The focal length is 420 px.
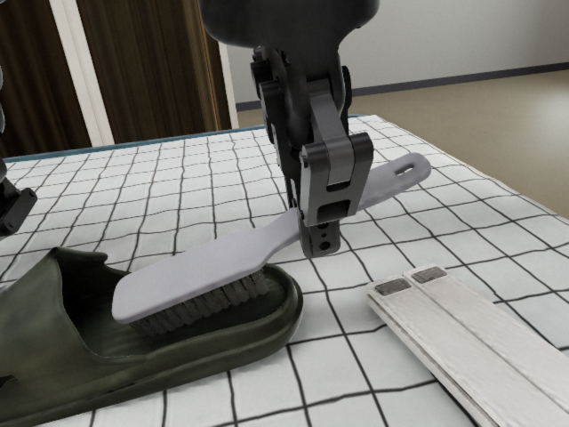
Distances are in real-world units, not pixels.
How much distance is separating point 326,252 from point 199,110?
35.00 inches

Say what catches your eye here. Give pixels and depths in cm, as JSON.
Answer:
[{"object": "long white slab", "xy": [452, 342], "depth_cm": 23.4}, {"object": "grey brush", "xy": [170, 288], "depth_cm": 25.1}]

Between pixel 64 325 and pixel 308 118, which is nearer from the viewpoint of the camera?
pixel 308 118

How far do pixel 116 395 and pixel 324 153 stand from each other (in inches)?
7.05

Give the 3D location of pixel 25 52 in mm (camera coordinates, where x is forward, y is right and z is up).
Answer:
(776, -474, 294)

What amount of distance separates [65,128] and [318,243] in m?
0.808

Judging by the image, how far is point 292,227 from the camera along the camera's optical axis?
9.75 inches

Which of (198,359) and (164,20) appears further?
(164,20)

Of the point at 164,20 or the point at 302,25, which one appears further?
the point at 164,20

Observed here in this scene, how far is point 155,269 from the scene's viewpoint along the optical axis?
0.269m

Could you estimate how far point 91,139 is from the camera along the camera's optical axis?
909mm

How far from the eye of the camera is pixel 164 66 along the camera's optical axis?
0.967 m

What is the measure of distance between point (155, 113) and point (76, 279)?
75.9 cm

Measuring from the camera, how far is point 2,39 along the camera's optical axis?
0.741 metres

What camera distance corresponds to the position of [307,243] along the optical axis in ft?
0.788

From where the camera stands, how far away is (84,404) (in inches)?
8.97

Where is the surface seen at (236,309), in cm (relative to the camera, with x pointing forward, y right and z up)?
(28.4, -3.2, -6.4)

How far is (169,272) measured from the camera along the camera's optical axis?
0.859 feet
